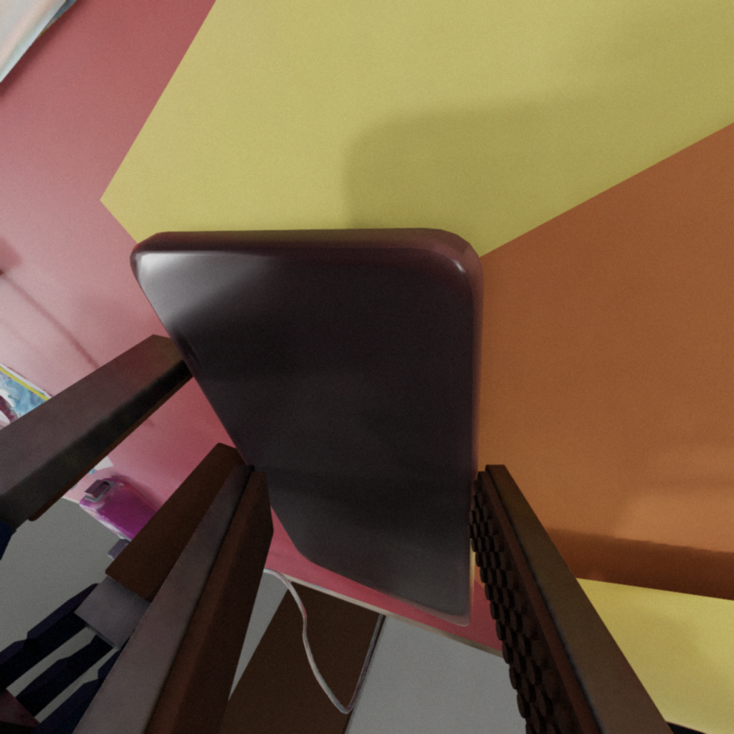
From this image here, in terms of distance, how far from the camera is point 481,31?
0.066 meters

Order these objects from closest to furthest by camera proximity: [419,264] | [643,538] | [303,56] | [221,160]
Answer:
[419,264], [303,56], [221,160], [643,538]

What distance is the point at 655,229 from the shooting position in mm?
72

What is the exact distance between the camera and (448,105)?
0.244 ft

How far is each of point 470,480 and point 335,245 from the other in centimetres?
6.3

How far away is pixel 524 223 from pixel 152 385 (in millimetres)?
97

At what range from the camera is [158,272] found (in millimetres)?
84

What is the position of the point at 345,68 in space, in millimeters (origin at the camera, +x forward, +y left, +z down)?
(78, 4, -60)

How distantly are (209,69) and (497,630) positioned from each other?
0.446 ft

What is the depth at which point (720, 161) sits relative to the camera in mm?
63

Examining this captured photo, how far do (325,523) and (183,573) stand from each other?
8.4 cm

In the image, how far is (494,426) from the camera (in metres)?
0.124

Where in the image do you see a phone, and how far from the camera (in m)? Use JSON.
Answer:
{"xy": [279, 338], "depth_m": 0.083}

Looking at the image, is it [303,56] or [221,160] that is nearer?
[303,56]

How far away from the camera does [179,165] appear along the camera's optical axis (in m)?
0.111

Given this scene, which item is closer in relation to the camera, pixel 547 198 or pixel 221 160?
pixel 547 198

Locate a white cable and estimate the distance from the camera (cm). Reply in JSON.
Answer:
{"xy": [351, 704], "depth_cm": 31.4}

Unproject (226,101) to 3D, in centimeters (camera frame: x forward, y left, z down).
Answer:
(9.3, 3.4, -6.4)

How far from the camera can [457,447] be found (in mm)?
85
